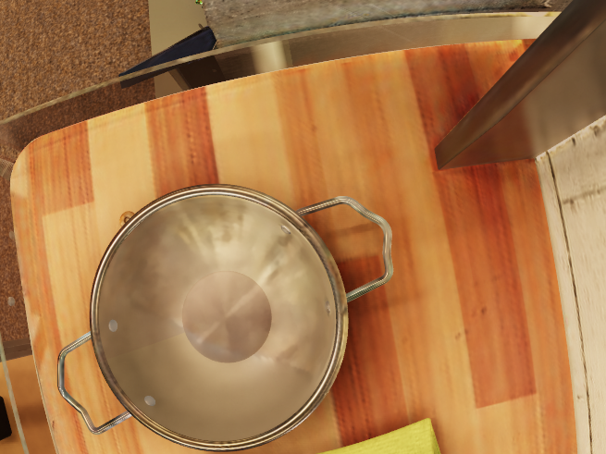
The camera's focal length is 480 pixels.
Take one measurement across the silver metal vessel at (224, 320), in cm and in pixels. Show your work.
Physical span: about 9.6 cm
Edges: (211, 451), (238, 185)
Span in pixels = sqrt((238 - 211)^2 + (451 - 185)^2) = 267 px
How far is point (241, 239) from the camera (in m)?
0.190
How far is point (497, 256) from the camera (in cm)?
19.6
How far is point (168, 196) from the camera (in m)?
0.166
